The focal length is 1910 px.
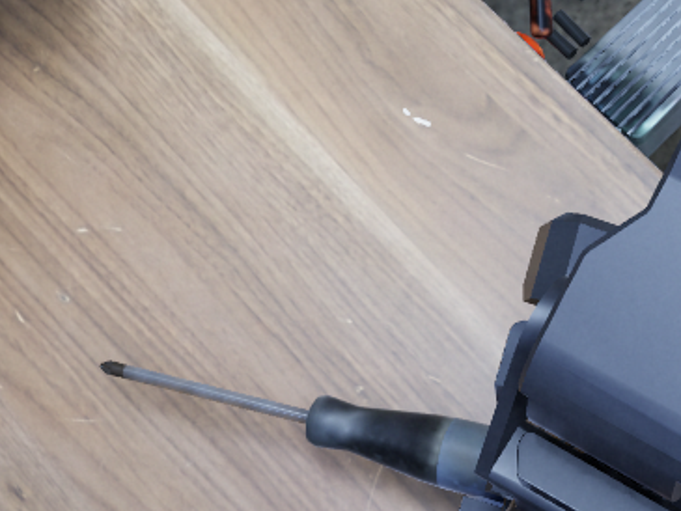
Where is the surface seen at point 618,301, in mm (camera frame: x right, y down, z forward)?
(83, 14, 569)

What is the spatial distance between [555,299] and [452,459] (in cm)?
23.9

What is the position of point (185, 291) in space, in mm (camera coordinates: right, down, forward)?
(-76, 18, 943)

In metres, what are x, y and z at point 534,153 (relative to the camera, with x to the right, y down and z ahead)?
(0.094, -0.049, 0.923)

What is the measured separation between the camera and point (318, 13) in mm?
968

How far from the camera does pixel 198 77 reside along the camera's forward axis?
0.973m

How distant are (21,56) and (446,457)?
337 millimetres

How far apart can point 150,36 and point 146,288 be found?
135 millimetres

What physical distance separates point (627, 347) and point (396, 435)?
27.4 cm

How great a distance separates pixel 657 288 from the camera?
56.5cm

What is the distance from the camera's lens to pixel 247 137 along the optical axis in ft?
3.144

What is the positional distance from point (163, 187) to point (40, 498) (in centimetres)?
16.5

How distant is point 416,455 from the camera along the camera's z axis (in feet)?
2.705

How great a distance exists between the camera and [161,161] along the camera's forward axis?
96.5 centimetres

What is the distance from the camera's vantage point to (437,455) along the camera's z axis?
0.820 m

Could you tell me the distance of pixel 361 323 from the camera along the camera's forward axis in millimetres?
918

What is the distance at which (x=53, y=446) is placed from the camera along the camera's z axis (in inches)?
36.85
